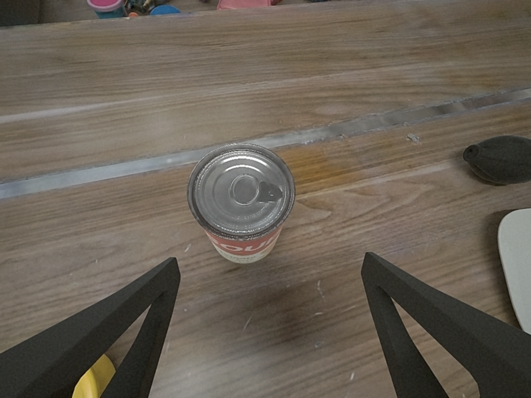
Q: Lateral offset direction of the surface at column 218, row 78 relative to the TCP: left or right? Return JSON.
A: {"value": "left"}
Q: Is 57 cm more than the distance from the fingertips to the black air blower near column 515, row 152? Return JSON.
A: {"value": true}
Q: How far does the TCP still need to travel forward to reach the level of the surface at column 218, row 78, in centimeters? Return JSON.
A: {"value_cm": 27.8}
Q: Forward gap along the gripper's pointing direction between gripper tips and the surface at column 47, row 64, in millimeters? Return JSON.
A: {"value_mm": 274}
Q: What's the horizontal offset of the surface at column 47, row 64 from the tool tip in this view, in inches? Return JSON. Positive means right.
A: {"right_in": -11.6}
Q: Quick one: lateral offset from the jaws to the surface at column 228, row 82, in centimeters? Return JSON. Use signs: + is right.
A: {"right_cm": -5.5}
